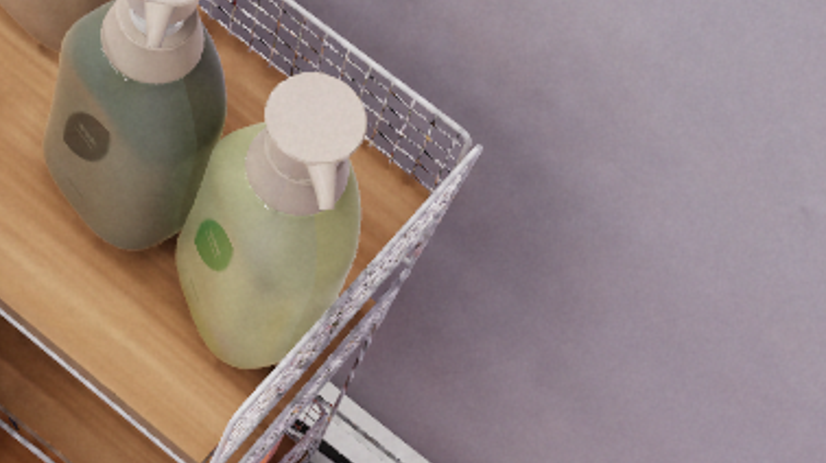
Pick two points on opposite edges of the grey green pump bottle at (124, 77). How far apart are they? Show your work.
Physical size ≈ 7.6 cm
Opposite edges: (59, 65), (227, 98)
Size in pixels = sqrt((227 - 59)^2 + (98 - 65)^2) = 171 px
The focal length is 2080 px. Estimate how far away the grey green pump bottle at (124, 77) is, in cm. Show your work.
Distance = focal length * physical size / size in pixels = 2080 * 7.6 / 171 = 92.4 cm
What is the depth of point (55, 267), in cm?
98.8
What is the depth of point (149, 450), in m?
1.13
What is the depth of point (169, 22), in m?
0.82
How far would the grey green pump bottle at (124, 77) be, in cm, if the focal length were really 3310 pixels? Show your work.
Distance = focal length * physical size / size in pixels = 3310 * 7.6 / 171 = 147.1 cm
